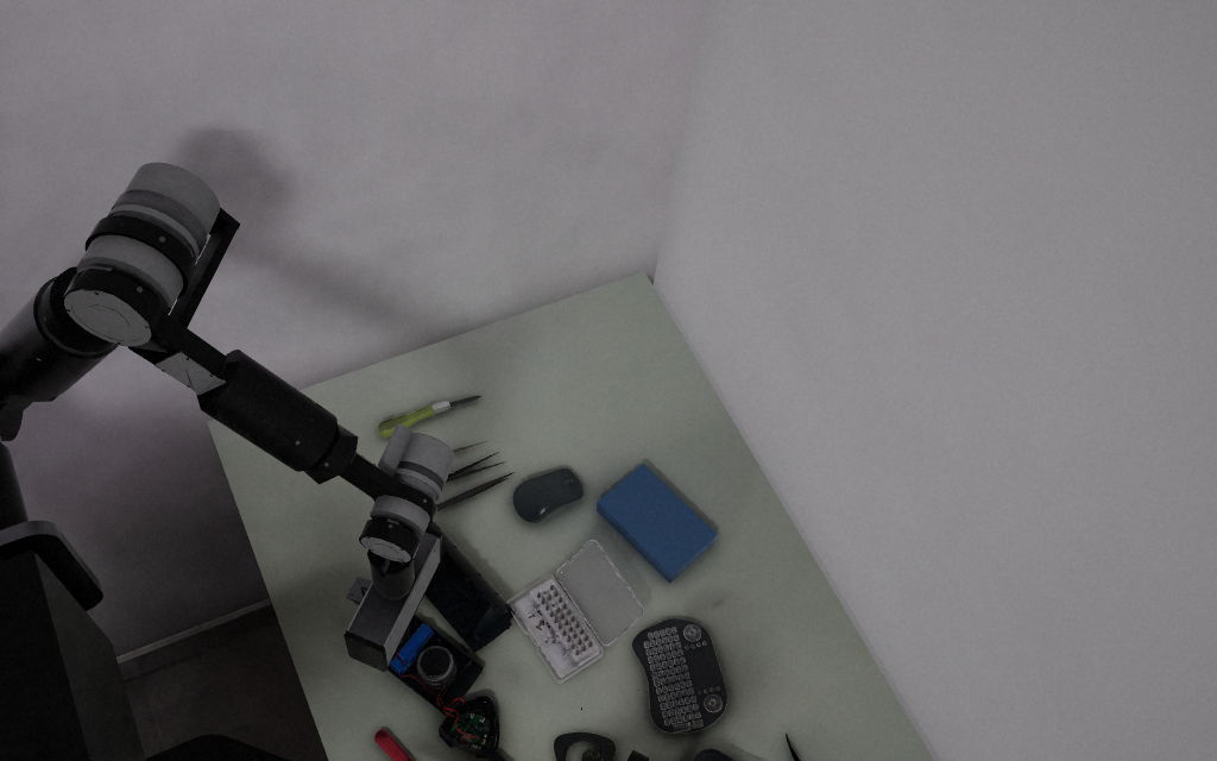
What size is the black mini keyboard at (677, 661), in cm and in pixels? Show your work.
Actual size ≈ 14.3 cm
Edges: (666, 619), (696, 731)
Size in the image = √((696 − 666)² + (731 − 619)²) = 116 px
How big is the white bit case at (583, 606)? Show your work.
Actual size ≈ 13.8 cm
Edges: (533, 642), (623, 579)
Size in the image = √((623 − 533)² + (642 − 579)²) = 110 px
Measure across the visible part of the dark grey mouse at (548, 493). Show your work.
Actual size ≈ 9.4 cm
Edges: (515, 510), (578, 478)
Size in the image = √((578 − 515)² + (510 − 478)²) = 71 px
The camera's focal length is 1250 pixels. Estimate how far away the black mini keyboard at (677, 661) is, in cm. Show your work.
Distance = focal length × actual size / size in the image = 1250 × 14.3 / 116 = 154.1 cm
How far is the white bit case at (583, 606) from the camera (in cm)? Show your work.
Distance = focal length × actual size / size in the image = 1250 × 13.8 / 110 = 156.8 cm
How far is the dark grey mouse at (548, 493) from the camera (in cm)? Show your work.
Distance = focal length × actual size / size in the image = 1250 × 9.4 / 71 = 165.5 cm
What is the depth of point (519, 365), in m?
1.77
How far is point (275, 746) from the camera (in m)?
2.23
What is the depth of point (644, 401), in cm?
175.6
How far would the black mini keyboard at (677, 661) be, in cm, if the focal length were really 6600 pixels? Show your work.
Distance = focal length × actual size / size in the image = 6600 × 14.3 / 116 = 813.6 cm
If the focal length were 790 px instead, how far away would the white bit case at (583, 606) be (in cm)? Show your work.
Distance = focal length × actual size / size in the image = 790 × 13.8 / 110 = 99.1 cm
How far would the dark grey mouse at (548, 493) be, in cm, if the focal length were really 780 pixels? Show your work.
Distance = focal length × actual size / size in the image = 780 × 9.4 / 71 = 103.3 cm
